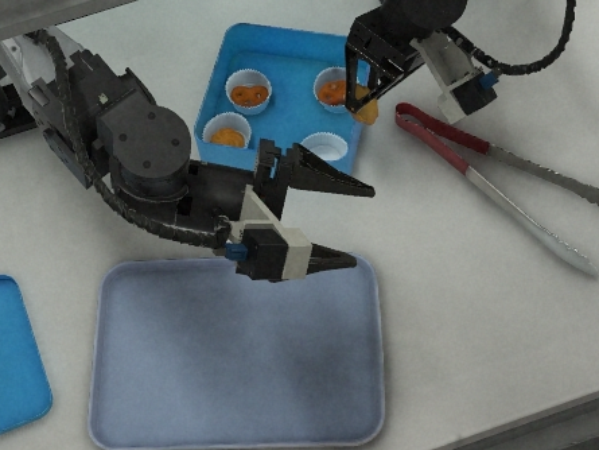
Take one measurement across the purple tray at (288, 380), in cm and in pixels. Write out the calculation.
Actual span ≈ 31.4 cm
Edges: (93, 356), (382, 348)
Span in pixels = sqrt((382 - 93)^2 + (356 - 348)^2) = 289 px
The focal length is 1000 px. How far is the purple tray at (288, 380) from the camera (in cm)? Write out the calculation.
Distance = focal length * actual span / span in pixels = 1000 * 31.4 / 289 = 108.7 cm
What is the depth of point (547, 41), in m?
1.248
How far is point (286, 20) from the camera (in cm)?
129.8
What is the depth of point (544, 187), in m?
1.149
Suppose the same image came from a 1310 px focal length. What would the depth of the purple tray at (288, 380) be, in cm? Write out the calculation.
Distance = focal length * actual span / span in pixels = 1310 * 31.4 / 289 = 142.3 cm
